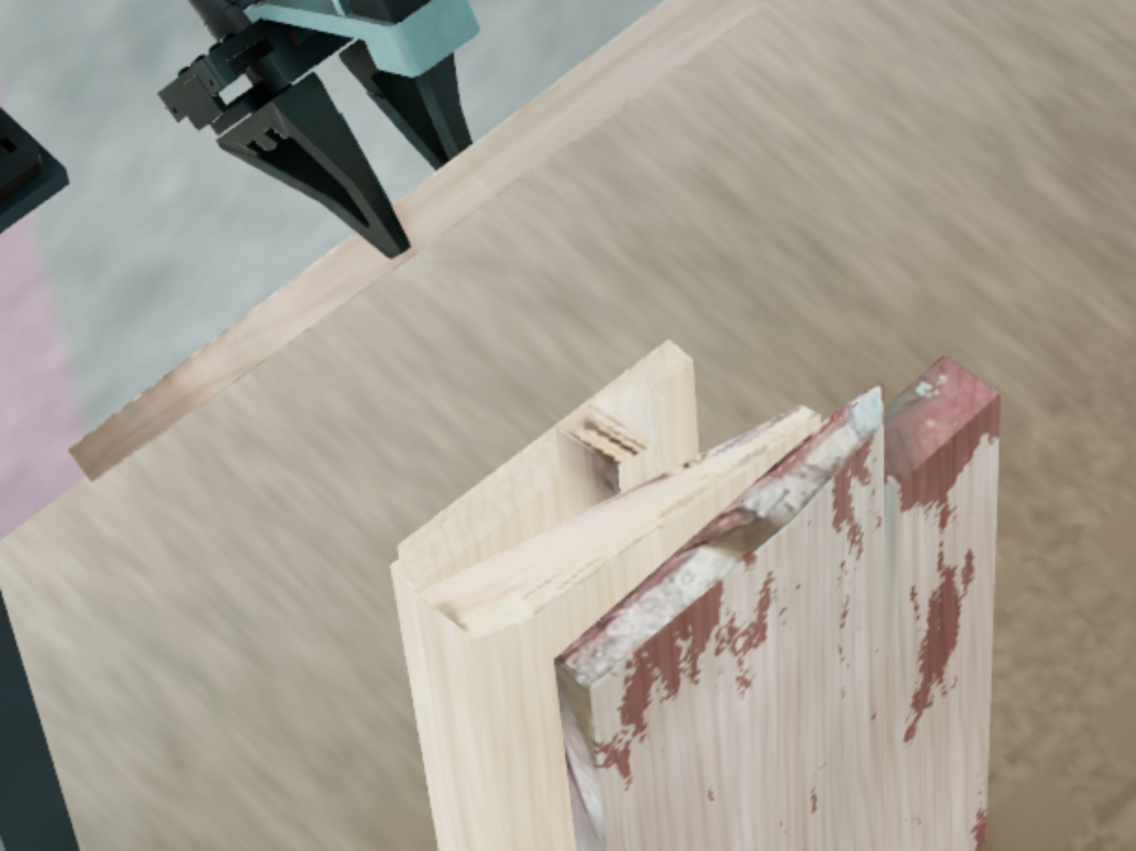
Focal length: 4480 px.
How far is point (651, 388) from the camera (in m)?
2.284
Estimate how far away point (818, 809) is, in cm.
251.2
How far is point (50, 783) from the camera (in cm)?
243.1
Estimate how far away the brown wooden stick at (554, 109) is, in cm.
146.9
